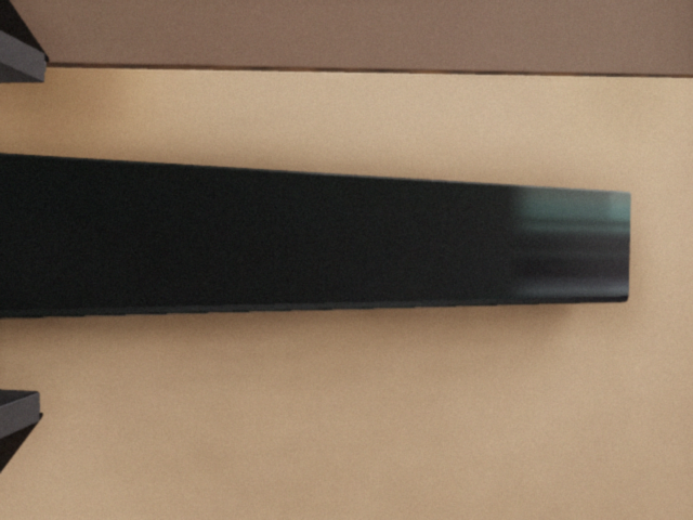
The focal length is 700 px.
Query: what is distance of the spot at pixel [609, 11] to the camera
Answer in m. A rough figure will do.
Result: roughly 0.27 m
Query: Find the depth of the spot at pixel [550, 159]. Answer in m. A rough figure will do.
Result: roughly 0.26 m
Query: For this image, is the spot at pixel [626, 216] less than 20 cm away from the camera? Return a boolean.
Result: false
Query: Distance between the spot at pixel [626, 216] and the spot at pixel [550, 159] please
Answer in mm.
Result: roughly 34 mm
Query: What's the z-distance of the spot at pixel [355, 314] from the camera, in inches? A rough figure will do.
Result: roughly 9 in
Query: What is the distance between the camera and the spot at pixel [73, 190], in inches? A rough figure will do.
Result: roughly 7 in
